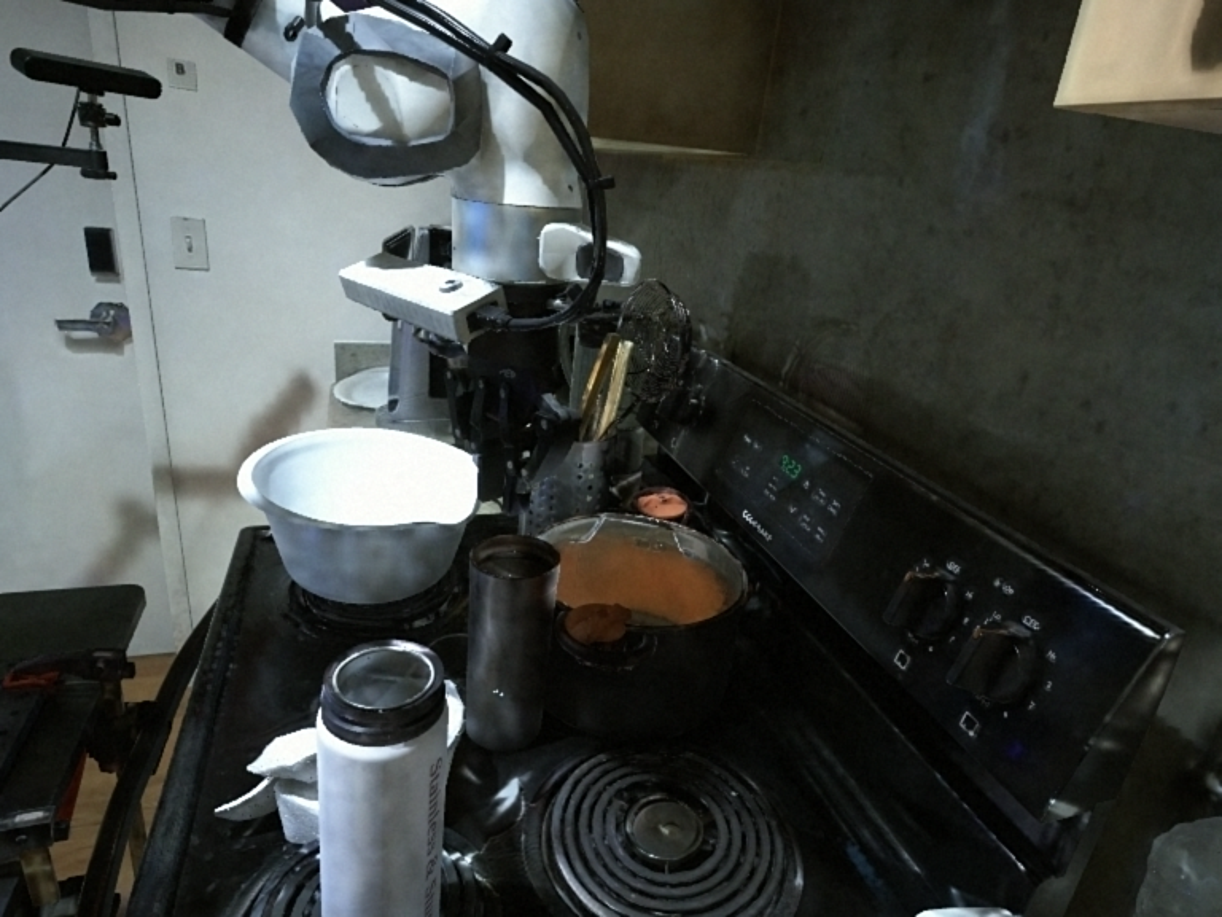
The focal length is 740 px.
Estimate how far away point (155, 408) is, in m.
1.724
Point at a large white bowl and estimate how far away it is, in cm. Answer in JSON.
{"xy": [396, 519], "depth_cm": 100.9}
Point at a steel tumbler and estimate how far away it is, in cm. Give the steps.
Position in the image: (516, 683)
Opposite edges: (509, 751), (515, 535)
Size in the image = sqrt((515 - 509)**2 + (751 - 535)**2) = 216 px
Real size ~ 19.6 cm
Distance from the camera = focal length * real size / size in the image = 740 * 19.6 / 216 = 67.1 cm
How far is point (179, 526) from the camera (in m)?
1.835
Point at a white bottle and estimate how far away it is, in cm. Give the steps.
Position in the image: (408, 725)
Opposite edges: (318, 778), (445, 778)
Size in the image = 445 - 318 = 127 px
Real size ~ 6.9 cm
Distance from the camera = focal length * real size / size in the image = 740 * 6.9 / 127 = 40.2 cm
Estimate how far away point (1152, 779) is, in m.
0.528
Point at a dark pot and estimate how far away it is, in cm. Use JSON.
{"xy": [649, 667], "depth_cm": 67.1}
